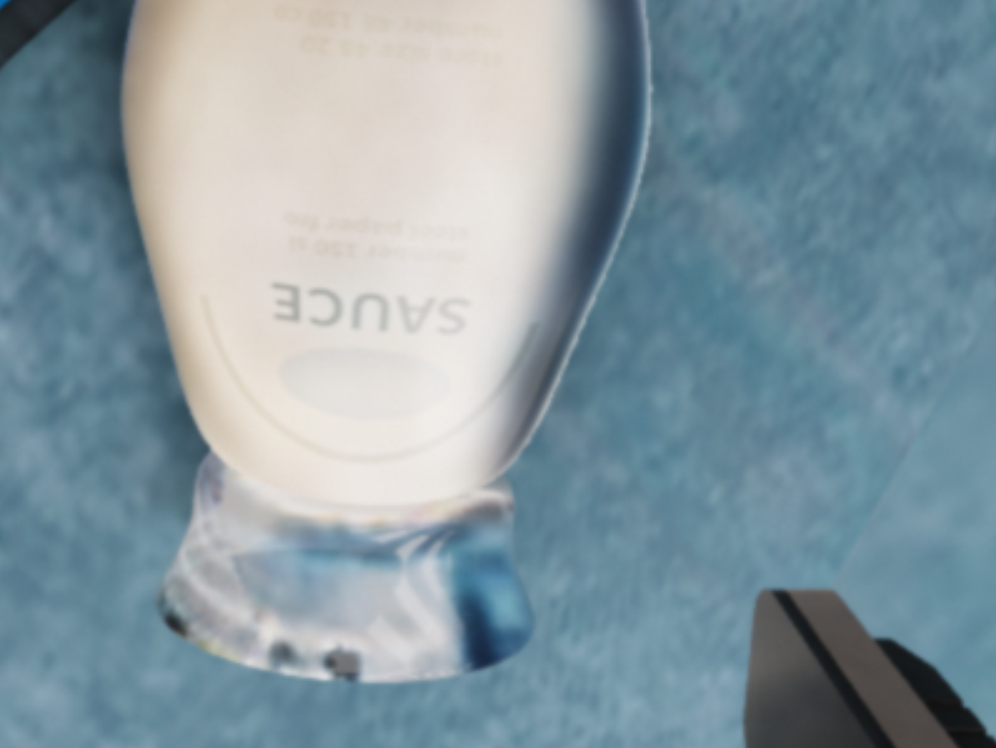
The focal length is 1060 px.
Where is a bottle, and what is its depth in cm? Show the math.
Location: (421, 276)
Edges: (142, 239), (603, 278)
Size in the image = sqrt((603 - 142)**2 + (278 - 239)**2) = 463 px
Real size ~ 8.2 cm
Depth = focal length * real size / size in the image = 1060 * 8.2 / 463 = 18.8 cm
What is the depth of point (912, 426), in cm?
23.7
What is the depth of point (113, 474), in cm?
24.3
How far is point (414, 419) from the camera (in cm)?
18.8
